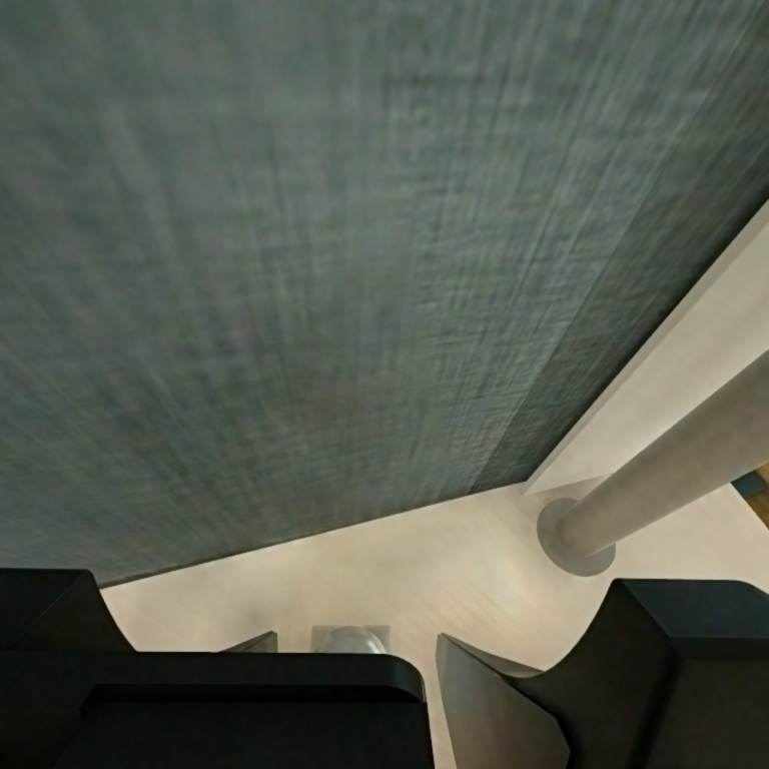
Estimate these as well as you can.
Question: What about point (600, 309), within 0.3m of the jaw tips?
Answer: yep

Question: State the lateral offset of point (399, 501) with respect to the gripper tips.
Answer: right: 0.019m

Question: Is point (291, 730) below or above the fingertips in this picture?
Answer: below

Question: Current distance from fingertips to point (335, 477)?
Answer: 0.059m

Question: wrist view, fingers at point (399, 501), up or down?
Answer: up

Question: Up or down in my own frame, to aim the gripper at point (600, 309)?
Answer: up

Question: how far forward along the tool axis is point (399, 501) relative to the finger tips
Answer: 0.068m

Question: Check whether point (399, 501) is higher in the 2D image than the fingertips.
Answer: yep

